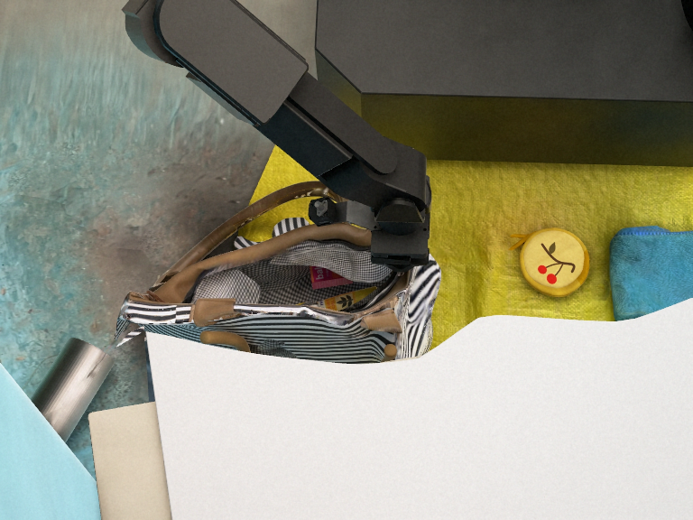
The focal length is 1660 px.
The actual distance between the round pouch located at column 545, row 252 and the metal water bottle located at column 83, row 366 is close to 0.6 m.
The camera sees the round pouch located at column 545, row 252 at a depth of 2.2 m.
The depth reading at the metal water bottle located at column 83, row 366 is 2.2 m.
